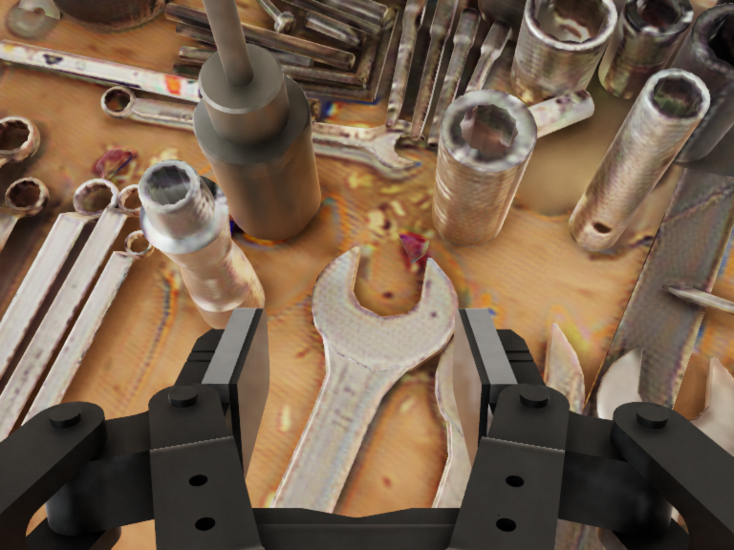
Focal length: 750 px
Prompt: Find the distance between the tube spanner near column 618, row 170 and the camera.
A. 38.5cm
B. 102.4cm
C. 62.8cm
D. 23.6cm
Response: D

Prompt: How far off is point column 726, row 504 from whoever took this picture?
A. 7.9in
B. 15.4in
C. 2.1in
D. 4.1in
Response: D

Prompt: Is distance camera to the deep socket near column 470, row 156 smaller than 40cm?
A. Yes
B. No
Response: A

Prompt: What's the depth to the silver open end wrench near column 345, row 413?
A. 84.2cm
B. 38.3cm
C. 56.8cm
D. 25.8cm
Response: D

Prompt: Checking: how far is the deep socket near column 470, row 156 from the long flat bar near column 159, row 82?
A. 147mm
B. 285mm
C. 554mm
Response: A

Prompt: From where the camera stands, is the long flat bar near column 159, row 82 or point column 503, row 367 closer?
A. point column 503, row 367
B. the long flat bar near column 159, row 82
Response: A

